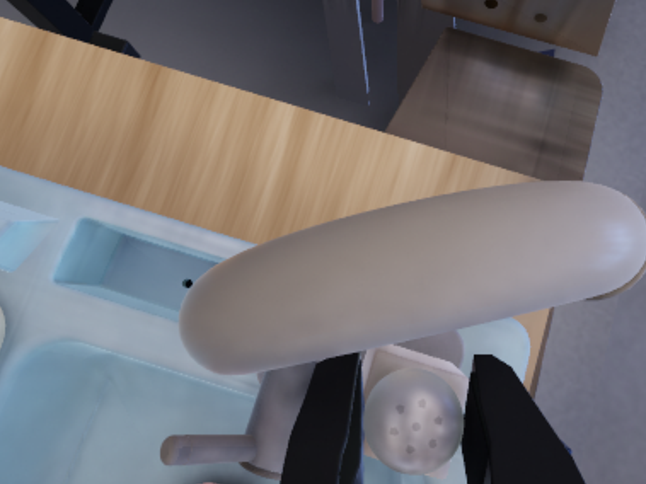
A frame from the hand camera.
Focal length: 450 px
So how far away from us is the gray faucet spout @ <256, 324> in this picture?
I'd estimate 6.1 cm.
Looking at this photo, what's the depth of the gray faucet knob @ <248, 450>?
Around 15.5 cm.
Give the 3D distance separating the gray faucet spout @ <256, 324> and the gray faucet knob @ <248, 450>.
My estimate is 11.3 cm.
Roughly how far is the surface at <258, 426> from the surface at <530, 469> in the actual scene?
Best guess: 10.3 cm.
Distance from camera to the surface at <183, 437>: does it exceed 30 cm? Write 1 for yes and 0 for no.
0
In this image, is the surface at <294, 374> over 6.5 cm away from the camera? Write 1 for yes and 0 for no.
1
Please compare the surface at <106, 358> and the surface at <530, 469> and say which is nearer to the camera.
The surface at <530, 469> is closest.
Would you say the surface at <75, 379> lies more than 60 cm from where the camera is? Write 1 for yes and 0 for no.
0
